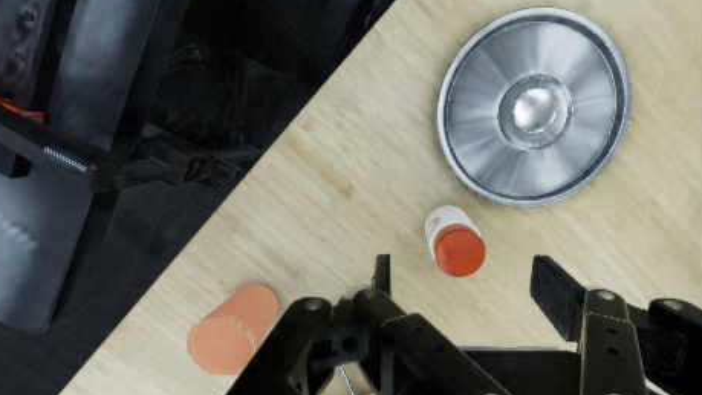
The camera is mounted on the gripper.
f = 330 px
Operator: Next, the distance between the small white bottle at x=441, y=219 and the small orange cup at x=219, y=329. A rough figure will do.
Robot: Approximately 17 centimeters
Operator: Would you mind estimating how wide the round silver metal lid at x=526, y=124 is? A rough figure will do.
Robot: Approximately 12 centimeters
